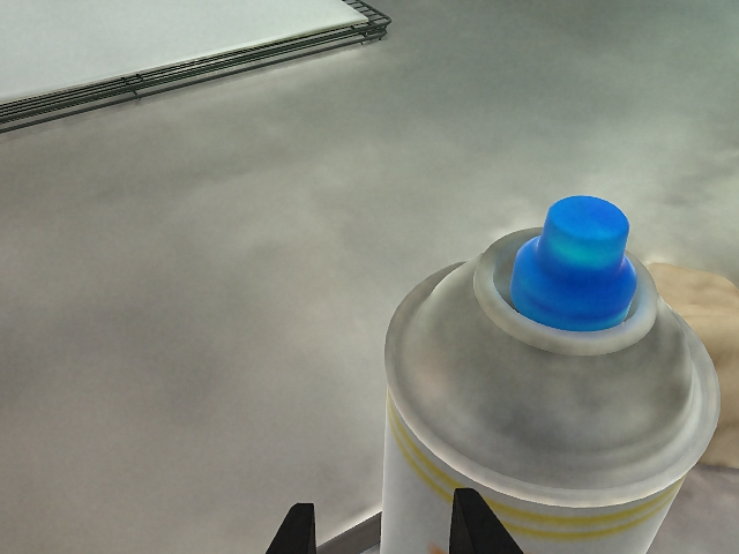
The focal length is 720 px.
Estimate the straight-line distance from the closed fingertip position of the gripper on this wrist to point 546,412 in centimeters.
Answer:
3.5

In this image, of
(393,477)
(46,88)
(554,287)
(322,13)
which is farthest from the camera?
(322,13)

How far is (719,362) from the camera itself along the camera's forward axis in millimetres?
392

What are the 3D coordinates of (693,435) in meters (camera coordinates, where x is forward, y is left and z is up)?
(0.136, -0.061, -0.030)

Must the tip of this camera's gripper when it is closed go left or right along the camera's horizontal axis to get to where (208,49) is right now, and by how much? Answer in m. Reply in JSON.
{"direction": "left", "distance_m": 0.172}

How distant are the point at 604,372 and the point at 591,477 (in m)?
0.019

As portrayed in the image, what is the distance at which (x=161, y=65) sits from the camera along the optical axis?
732 mm

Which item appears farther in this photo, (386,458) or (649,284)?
(386,458)

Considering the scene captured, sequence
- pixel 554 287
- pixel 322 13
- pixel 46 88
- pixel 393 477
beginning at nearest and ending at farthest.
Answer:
pixel 554 287, pixel 393 477, pixel 46 88, pixel 322 13

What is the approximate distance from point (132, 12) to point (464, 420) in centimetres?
83.2

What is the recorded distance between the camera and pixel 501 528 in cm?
9.5

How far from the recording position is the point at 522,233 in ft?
0.478

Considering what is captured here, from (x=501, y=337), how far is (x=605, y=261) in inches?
0.88

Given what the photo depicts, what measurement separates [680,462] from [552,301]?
1.46 inches

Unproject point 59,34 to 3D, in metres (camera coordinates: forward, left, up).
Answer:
(0.788, 0.340, 0.267)

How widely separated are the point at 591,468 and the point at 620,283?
0.107ft

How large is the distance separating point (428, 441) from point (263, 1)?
82.5 cm

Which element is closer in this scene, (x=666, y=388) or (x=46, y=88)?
(x=666, y=388)

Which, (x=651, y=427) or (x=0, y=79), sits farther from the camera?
(x=0, y=79)

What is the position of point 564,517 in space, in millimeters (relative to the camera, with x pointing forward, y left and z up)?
(129, -35, -43)

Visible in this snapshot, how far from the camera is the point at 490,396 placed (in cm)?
12.9

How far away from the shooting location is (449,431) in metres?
0.134

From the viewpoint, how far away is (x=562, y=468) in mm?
127

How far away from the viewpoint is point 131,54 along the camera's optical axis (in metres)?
0.750

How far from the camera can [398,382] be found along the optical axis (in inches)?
5.65

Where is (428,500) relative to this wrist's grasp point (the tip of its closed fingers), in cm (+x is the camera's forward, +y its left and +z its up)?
(3.3, -1.0, -0.7)
